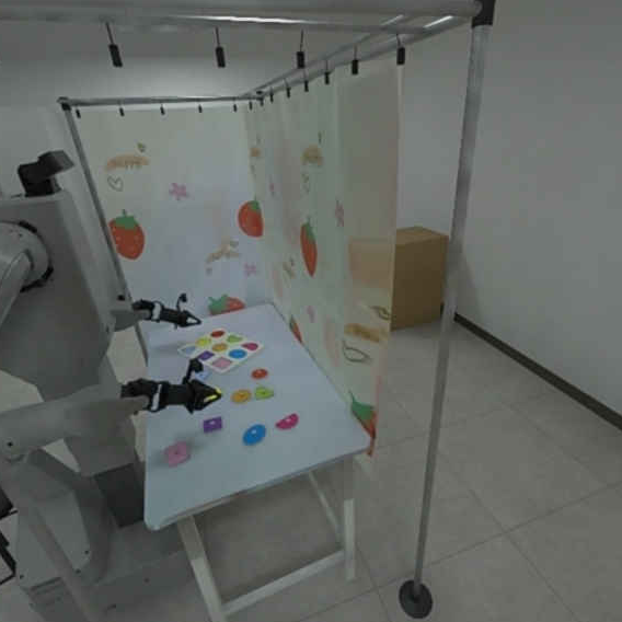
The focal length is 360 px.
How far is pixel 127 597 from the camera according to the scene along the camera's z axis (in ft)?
4.173

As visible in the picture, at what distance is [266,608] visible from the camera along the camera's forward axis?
1310 millimetres

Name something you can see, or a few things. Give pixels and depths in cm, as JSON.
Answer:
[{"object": "shape puzzle board", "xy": [225, 352], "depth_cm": 151.5}]

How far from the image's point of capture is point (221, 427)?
111.9 cm

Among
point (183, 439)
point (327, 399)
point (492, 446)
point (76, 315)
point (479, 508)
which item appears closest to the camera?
point (76, 315)

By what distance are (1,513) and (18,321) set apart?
0.781 meters

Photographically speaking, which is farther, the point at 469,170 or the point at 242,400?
the point at 242,400

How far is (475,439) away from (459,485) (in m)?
0.335

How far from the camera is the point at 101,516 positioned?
4.320 feet

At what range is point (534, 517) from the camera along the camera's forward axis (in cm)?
153.3

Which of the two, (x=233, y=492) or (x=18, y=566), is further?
(x=18, y=566)

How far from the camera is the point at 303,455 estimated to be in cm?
100.3

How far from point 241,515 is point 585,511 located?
1.516 meters

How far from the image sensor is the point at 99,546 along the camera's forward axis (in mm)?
1235

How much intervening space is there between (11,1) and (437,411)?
3.294 ft

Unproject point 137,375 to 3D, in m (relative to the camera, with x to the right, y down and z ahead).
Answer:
(-1.294, 0.491, 2.729)

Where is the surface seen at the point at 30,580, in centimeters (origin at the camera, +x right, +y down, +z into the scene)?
(-86.6, 83.9, 112.5)

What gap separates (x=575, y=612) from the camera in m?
1.224
